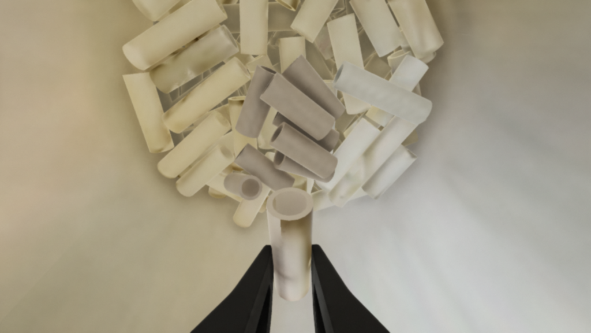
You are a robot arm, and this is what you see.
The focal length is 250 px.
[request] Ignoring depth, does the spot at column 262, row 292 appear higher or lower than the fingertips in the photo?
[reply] Lower.
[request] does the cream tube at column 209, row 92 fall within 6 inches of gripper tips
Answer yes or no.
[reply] Yes.
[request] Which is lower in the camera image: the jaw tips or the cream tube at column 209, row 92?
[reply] The jaw tips.
